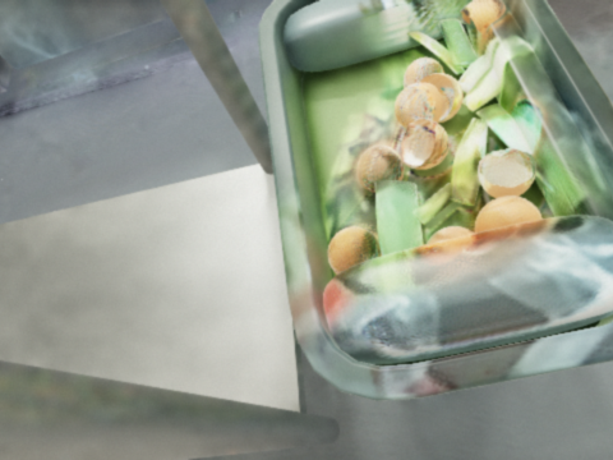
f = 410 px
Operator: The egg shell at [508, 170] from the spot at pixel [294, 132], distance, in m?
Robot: 0.18
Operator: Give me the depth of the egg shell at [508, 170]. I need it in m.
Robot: 0.32
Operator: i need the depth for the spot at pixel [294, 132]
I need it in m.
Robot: 0.35
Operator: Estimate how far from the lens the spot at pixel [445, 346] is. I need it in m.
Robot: 0.25
